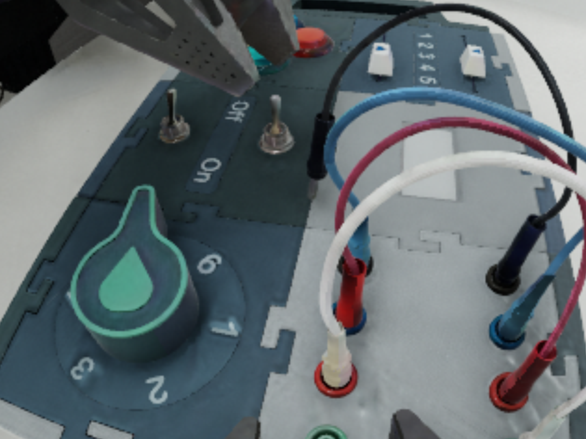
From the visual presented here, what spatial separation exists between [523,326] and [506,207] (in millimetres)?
66

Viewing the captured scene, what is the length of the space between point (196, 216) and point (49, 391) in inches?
3.65

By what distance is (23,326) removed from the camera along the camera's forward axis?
159 millimetres

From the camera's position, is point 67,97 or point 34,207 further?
point 67,97

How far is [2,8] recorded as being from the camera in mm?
462

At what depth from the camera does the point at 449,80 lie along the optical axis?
0.834 ft

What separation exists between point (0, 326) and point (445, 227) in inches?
7.23

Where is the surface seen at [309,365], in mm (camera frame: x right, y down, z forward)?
(5, 48, 148)

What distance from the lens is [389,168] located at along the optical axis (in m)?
0.207

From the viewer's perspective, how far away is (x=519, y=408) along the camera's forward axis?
129mm

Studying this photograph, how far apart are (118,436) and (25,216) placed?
248 millimetres

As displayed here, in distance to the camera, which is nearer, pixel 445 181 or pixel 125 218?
pixel 125 218

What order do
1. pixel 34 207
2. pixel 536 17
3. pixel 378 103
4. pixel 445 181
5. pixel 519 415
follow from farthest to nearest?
pixel 536 17, pixel 34 207, pixel 445 181, pixel 519 415, pixel 378 103

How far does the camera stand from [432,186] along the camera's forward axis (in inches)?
7.88

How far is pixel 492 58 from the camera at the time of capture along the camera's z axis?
272 mm

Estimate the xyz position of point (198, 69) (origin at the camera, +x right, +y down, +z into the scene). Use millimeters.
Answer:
(-31, -48, 143)

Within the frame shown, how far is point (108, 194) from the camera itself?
8.10 inches
